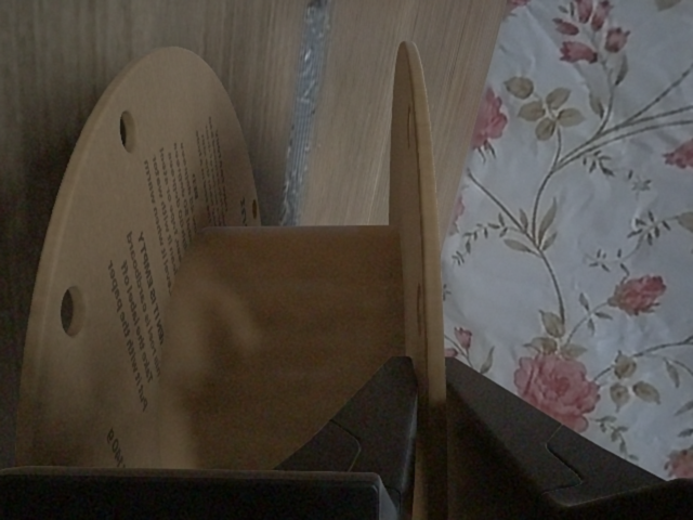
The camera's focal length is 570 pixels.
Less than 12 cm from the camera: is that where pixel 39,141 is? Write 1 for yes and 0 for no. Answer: 0
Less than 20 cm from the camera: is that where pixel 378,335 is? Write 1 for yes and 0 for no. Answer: 1
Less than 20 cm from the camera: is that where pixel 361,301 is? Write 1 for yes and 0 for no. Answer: 1
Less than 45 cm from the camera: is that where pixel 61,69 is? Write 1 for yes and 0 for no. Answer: 1
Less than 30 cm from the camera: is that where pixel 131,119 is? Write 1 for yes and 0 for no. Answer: 1
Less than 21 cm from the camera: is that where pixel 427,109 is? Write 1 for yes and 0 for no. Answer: 1
